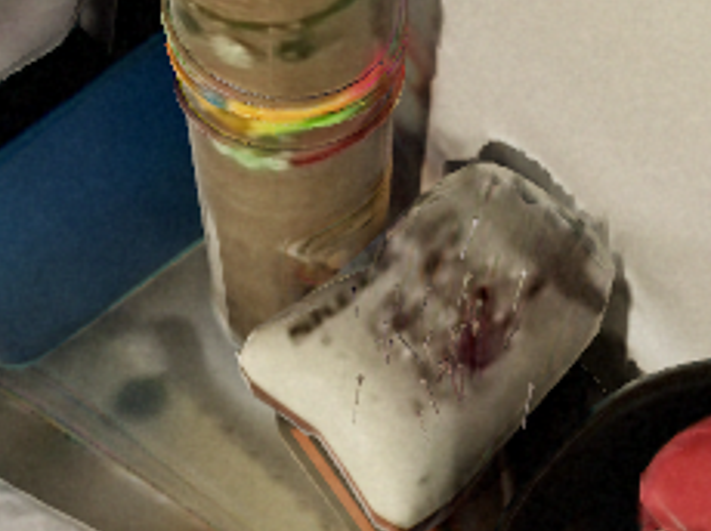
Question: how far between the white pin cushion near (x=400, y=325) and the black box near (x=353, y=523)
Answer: 86 mm.

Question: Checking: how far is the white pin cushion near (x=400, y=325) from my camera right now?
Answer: 465 mm.

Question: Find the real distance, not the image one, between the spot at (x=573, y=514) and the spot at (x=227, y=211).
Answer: 175 mm.

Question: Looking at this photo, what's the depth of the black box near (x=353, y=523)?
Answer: 525 mm.

